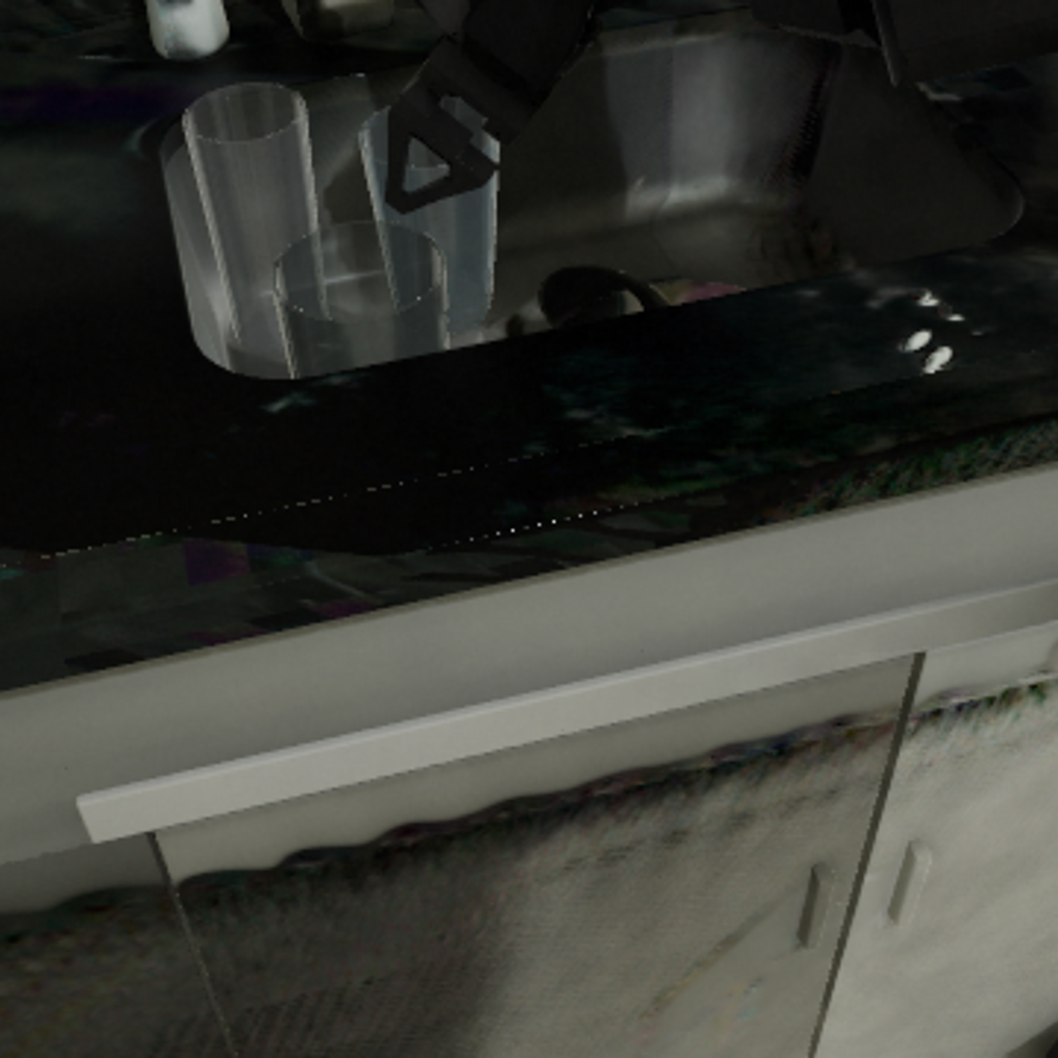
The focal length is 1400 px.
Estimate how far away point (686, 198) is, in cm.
99.8
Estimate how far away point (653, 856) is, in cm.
84.5
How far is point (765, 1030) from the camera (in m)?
1.053
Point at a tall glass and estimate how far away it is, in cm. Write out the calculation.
Location: (242, 213)
Edges: (212, 232), (317, 206)
Size in the image = √((317 - 212)² + (232 - 206)²) = 108 px
Actual size ≈ 6.7 cm
Distance = focal length × actual size / size in the image = 1400 × 6.7 / 108 = 86.9 cm
